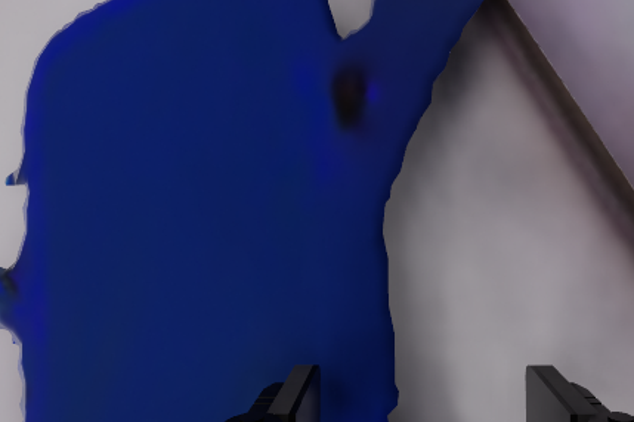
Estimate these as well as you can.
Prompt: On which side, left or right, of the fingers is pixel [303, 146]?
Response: Left

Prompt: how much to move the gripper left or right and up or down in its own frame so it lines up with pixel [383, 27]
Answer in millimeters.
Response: 12 mm left and 112 mm up

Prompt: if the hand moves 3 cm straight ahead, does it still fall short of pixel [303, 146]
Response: No

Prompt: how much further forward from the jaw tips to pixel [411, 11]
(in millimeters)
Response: 6 mm

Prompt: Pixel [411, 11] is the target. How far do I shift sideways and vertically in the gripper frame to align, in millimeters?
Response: 3 mm left and 116 mm up

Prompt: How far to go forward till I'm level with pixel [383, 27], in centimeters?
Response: 1.0 cm

